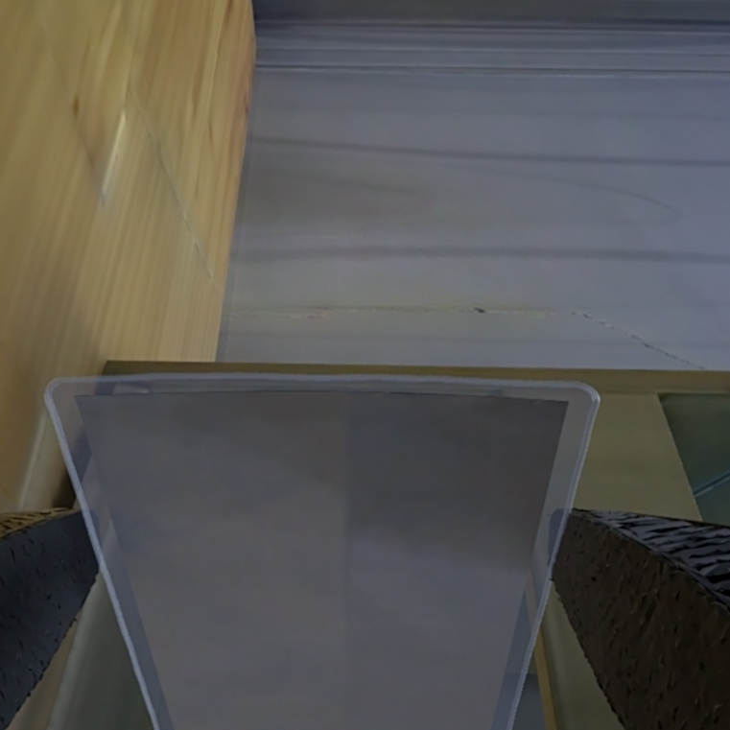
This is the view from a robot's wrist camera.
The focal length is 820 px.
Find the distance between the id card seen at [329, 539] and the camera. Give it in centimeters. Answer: 13.1 centimeters or so.
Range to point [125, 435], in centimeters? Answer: Its depth is about 11.5 centimeters.
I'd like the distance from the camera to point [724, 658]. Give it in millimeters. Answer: Roughly 77 millimeters from the viewpoint.
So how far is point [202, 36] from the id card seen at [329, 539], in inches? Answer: Somewhere around 16.0 inches.
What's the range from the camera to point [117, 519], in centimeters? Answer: Depth: 12.6 centimeters.
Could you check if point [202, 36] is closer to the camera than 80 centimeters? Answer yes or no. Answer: Yes.
